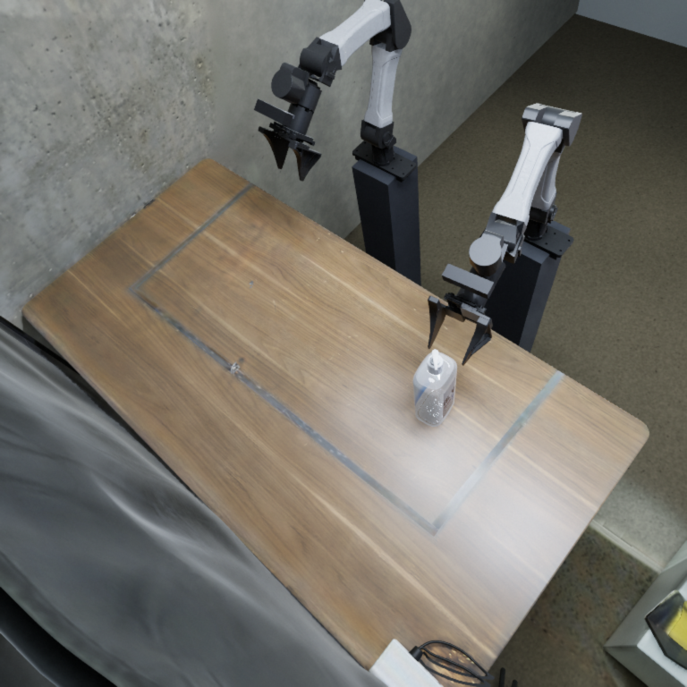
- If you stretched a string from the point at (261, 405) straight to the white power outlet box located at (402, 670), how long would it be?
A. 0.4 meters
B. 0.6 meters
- B
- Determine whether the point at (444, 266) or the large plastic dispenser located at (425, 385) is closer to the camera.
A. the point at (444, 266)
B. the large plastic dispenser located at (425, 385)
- B
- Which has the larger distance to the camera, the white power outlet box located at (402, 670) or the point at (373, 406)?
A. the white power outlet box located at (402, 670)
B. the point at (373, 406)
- B
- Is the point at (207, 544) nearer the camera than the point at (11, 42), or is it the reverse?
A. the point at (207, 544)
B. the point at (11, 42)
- A
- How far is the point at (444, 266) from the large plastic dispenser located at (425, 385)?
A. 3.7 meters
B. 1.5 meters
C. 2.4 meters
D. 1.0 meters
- B
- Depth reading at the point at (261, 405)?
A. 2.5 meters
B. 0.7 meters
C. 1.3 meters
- C
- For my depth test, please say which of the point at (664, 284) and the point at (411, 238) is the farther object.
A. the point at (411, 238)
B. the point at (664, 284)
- B
